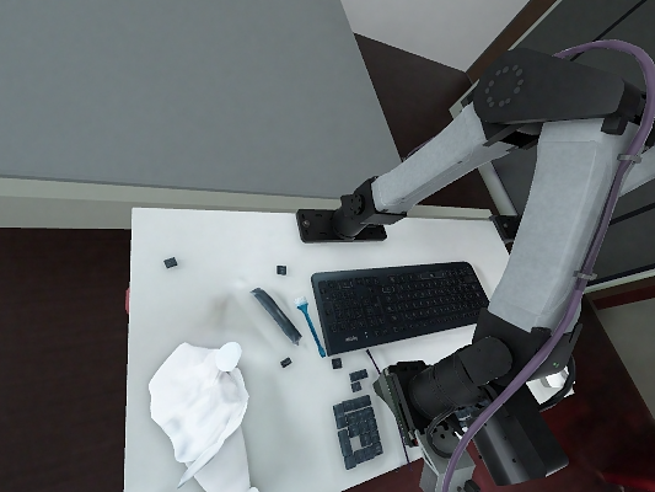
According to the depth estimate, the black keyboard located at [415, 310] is 24 inches from the camera.
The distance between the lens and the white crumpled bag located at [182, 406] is 14 inches.
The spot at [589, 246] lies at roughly 10 inches from the camera.
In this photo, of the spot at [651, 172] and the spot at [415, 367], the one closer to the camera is the spot at [415, 367].
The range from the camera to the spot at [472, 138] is 13 inches.
